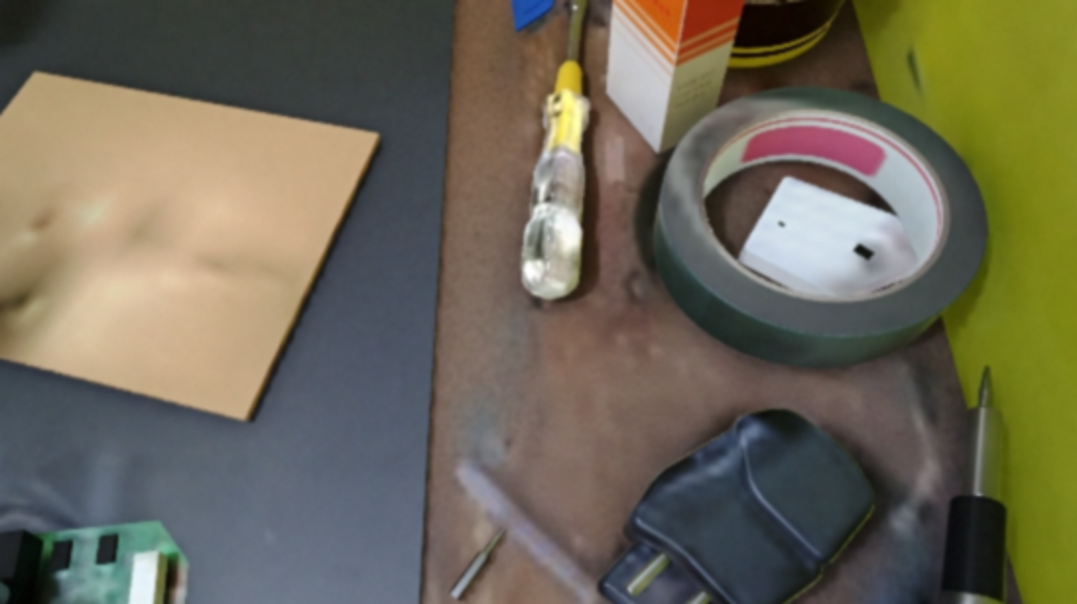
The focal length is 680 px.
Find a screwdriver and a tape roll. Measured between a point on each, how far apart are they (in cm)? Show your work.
Screwdriver: pixel (552, 183), depth ≈ 24.4 cm
Tape roll: pixel (938, 223), depth ≈ 22.8 cm
Gap in the image plane ≈ 12.9 cm
Depth gap = 24.4 − 22.8 = 1.6 cm
Distance = √(gap in the image plane² + depth gap²) = √(12.9² + 1.6²) = 13.0 cm
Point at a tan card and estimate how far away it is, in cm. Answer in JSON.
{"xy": [105, 223], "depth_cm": 26.0}
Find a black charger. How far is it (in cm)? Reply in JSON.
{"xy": [766, 532], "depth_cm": 18.6}
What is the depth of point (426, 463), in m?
0.22
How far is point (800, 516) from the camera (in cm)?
18.4
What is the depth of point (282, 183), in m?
0.27
